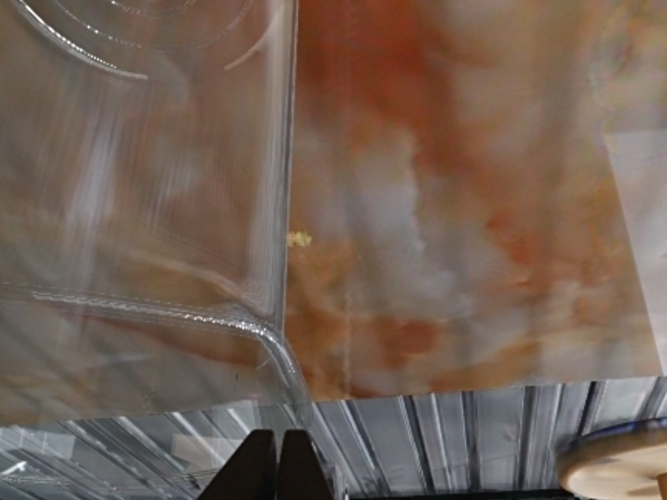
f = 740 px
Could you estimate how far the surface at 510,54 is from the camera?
23.6 centimeters
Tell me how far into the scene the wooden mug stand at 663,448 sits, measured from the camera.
50.4 centimeters
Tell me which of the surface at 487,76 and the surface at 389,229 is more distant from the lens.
the surface at 389,229
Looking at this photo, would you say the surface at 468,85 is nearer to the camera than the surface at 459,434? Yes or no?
yes
